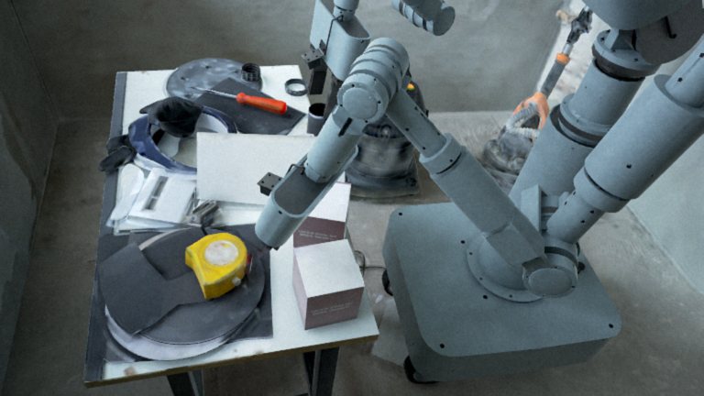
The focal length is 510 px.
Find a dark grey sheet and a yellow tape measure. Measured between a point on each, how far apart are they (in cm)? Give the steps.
Dark grey sheet: at (173, 250), depth ≈ 81.7 cm
Yellow tape measure: at (219, 275), depth ≈ 74.4 cm
Offset in the image plane ≈ 9.7 cm
Depth offset = 81.7 - 74.4 = 7.3 cm
Total distance = √(offset in the image plane² + depth offset²) = √(9.7² + 7.3²) = 12.1 cm
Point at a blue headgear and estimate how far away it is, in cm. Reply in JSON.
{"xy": [145, 131], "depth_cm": 98.7}
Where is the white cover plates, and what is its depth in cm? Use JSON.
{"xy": [164, 209], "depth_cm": 87.7}
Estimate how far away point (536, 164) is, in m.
1.12
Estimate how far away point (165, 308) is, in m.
0.74
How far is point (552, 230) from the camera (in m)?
0.66
